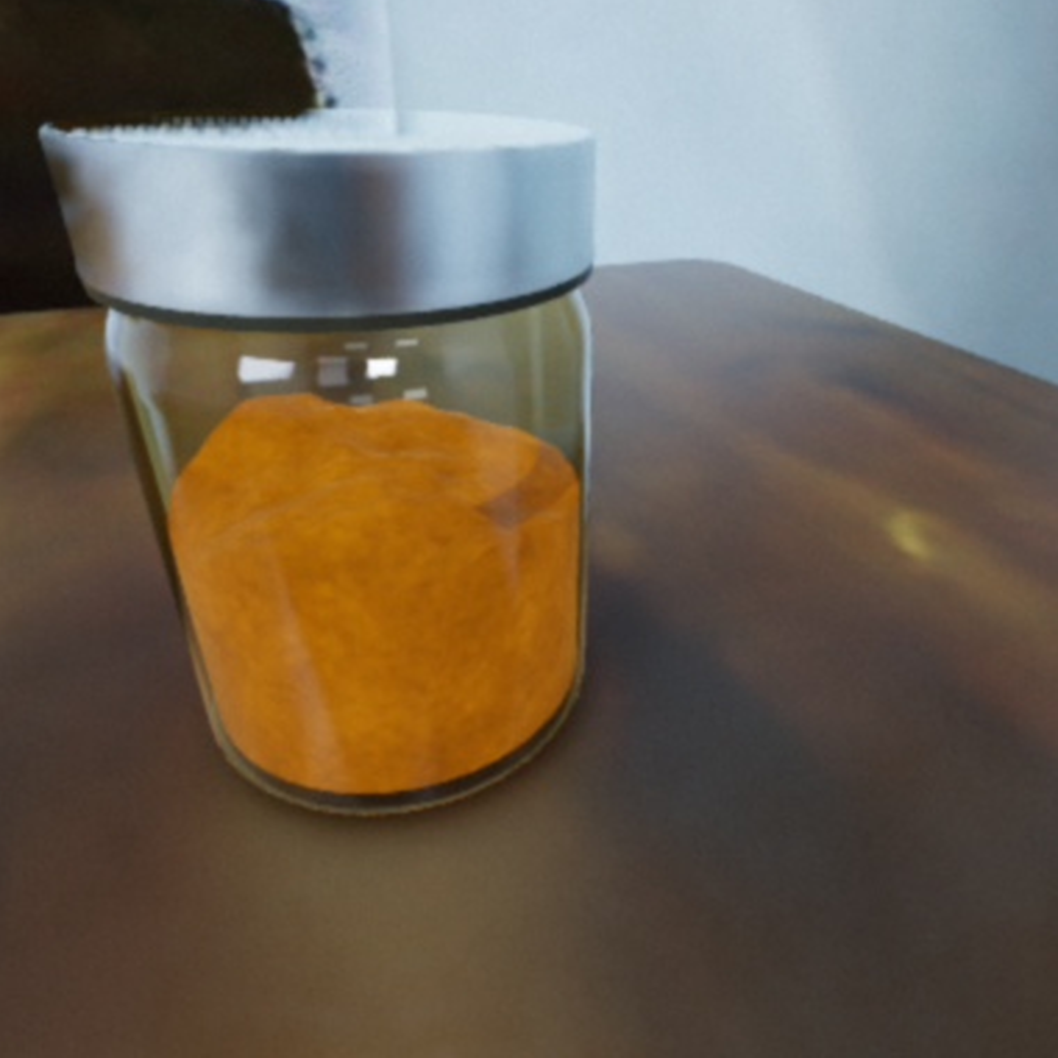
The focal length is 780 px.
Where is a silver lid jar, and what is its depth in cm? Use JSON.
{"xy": [438, 527], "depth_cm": 11.9}
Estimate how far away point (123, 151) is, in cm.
9.2
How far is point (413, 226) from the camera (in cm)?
9.8
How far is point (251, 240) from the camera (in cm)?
9.4
